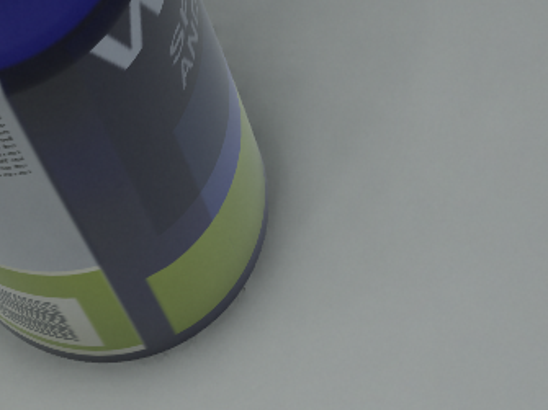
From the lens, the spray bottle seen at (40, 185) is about 21.2in away.
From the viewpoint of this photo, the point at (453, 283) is 24.8in away.
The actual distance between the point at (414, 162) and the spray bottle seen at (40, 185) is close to 4.3in.
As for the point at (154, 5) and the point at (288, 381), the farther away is the point at (288, 381).
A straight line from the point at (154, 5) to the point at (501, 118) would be 5.1in long.
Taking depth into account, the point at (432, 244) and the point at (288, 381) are 1.2in apart.
